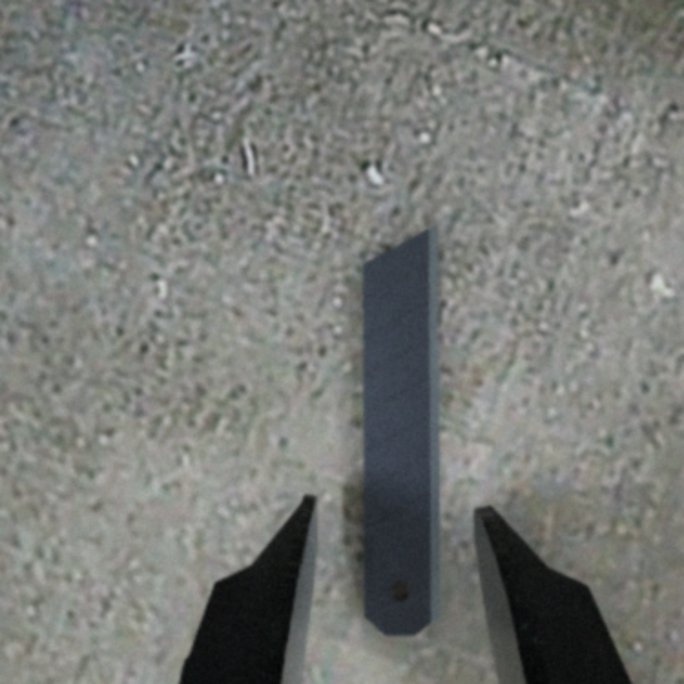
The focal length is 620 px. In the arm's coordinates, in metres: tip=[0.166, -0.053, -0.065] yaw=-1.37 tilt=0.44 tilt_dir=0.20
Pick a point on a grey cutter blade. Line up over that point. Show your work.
Grey cutter blade: pixel (413, 267)
Spot straight below the gripper: (394, 504)
Gap right in the picture ≈ 0.004 m
Gap up in the picture ≈ 0.056 m
Picture right, in the arm's axes = (cos(yaw), sin(yaw)) = (cos(-1.37), sin(-1.37)) = (0.199, -0.980)
Picture up, in the arm's axes = (-sin(yaw), cos(yaw)) = (0.980, 0.199)
Move = gap right × picture right + gap up × picture up = 0.004 × (0.199, -0.980) + 0.056 × (0.980, 0.199) = (0.056, 0.007) m
Target = tip + move = (0.166, -0.053) + (0.056, 0.007) = (0.222, -0.046) m
Distance to move = √(0.056² + 0.007²) = 0.056 m
Lined up already (within 0.02 m)? 0.056 ≥ 0.02, so no
